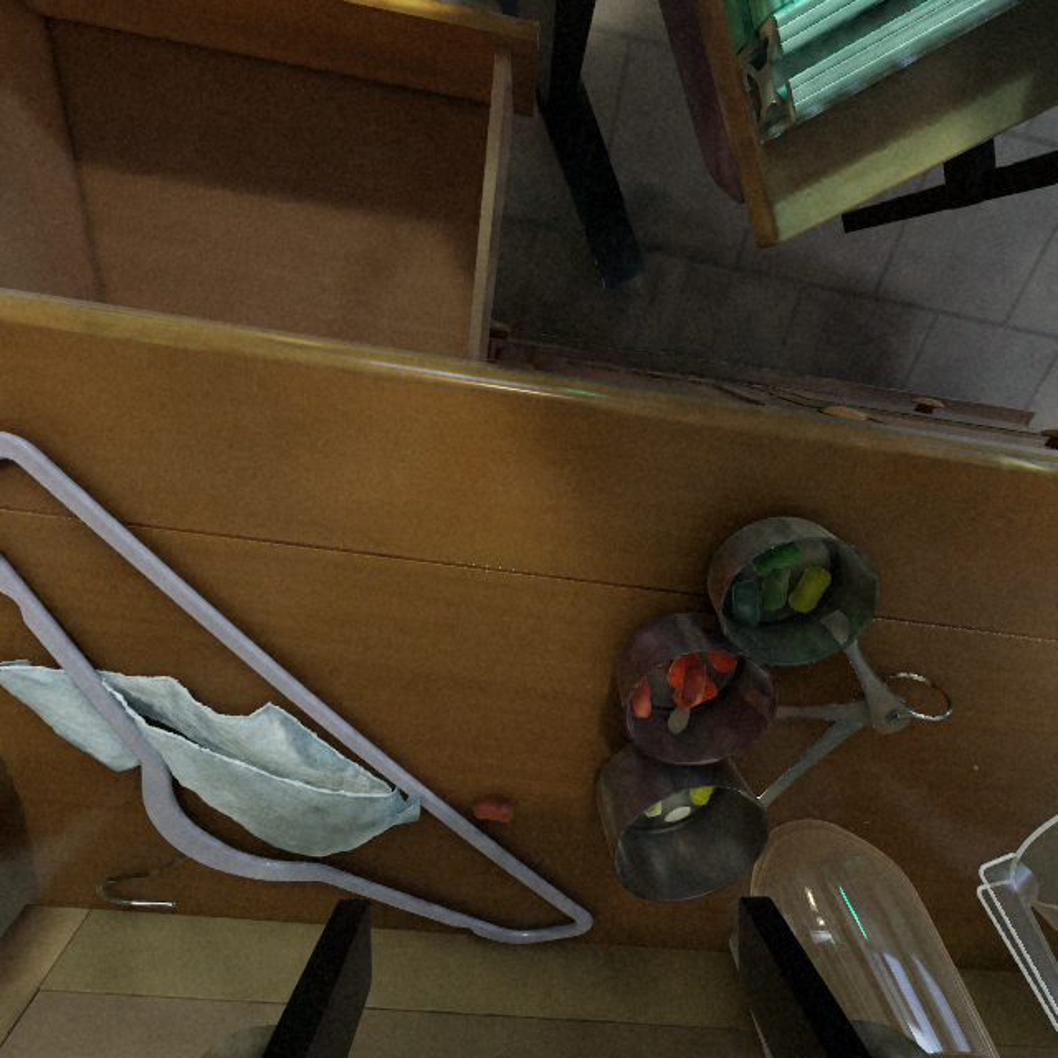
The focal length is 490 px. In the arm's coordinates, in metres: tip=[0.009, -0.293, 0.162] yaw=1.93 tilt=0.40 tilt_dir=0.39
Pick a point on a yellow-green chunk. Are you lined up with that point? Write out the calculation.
Yellow-green chunk: at (805, 600)
Going straight down, the gripper lands at: (537, 614)
Error right in the image ≈ 0.123 m
Error up in the image ≈ 0.016 m
Image right, in the arm's axes = (cos(yaw), sin(yaw)) = (cos(1.93), sin(1.93)) = (-0.352, 0.936)
Image up, in the arm's axes = (-sin(yaw), cos(yaw)) = (-0.936, -0.352)
Move = error right × image right + error up × image up = 0.123 × (-0.352, 0.936) + 0.016 × (-0.936, -0.352) = (-0.058, 0.109) m
New position = tip + move = (0.009, -0.293) + (-0.058, 0.109) = (-0.049, -0.184) m
Distance to move = √((-0.058)² + 0.109²) = 0.123 m
Lined up (within 0.02 m)? 0.123 ≥ 0.02, so no
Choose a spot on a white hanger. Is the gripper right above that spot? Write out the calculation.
White hanger: at (242, 862)
Going straight down, the gripper lands at: (537, 614)
Error right in the image ≈ -0.181 m
Error up in the image ≈ -0.175 m
Image right, in the arm's axes = (cos(yaw), sin(yaw)) = (cos(1.93), sin(1.93)) = (-0.352, 0.936)
Image up, in the arm's axes = (-sin(yaw), cos(yaw)) = (-0.936, -0.352)
Move = error right × image right + error up × image up = -0.181 × (-0.352, 0.936) + (-0.175) × (-0.936, -0.352) = (0.228, -0.108) m
New position = tip + move = (0.009, -0.293) + (0.228, -0.108) = (0.237, -0.401) m
Distance to move = √(0.228² + (-0.108)²) = 0.252 m
Lined up (within 0.02 m)? 0.252 ≥ 0.02, so no
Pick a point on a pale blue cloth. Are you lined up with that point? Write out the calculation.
Pale blue cloth: at (280, 805)
Going straight down, the gripper lands at: (537, 614)
Error right in the image ≈ -0.135 m
Error up in the image ≈ -0.101 m
Image right, in the arm's axes = (cos(yaw), sin(yaw)) = (cos(1.93), sin(1.93)) = (-0.352, 0.936)
Image up, in the arm's axes = (-sin(yaw), cos(yaw)) = (-0.936, -0.352)
Move = error right × image right + error up × image up = -0.135 × (-0.352, 0.936) + (-0.101) × (-0.936, -0.352) = (0.142, -0.091) m
New position = tip + move = (0.009, -0.293) + (0.142, -0.091) = (0.151, -0.384) m
Distance to move = √(0.142² + (-0.091)²) = 0.169 m
Lined up (within 0.02 m)? 0.169 ≥ 0.02, so no
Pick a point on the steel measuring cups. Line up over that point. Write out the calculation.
Steel measuring cups: at (797, 637)
Going straight down, the gripper lands at: (537, 614)
Error right in the image ≈ 0.122 m
Error up in the image ≈ -0.002 m
Image right, in the arm's axes = (cos(yaw), sin(yaw)) = (cos(1.93), sin(1.93)) = (-0.352, 0.936)
Image up, in the arm's axes = (-sin(yaw), cos(yaw)) = (-0.936, -0.352)
Move = error right × image right + error up × image up = 0.122 × (-0.352, 0.936) + (-0.002) × (-0.936, -0.352) = (-0.041, 0.115) m
New position = tip + move = (0.009, -0.293) + (-0.041, 0.115) = (-0.032, -0.178) m
Distance to move = √((-0.041)² + 0.115²) = 0.122 m
Lined up to begin with (within 0.02 m)? 0.122 ≥ 0.02, so no
